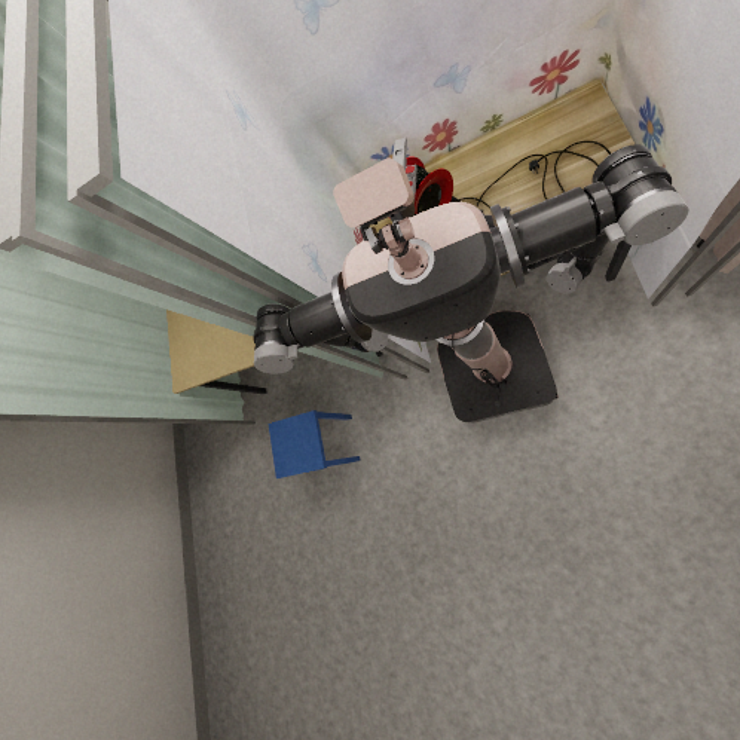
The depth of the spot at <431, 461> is 2253 millimeters.
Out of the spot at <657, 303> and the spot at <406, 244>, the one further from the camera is the spot at <657, 303>.
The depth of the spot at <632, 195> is 658 millimeters.
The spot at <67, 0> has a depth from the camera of 638 millimeters.
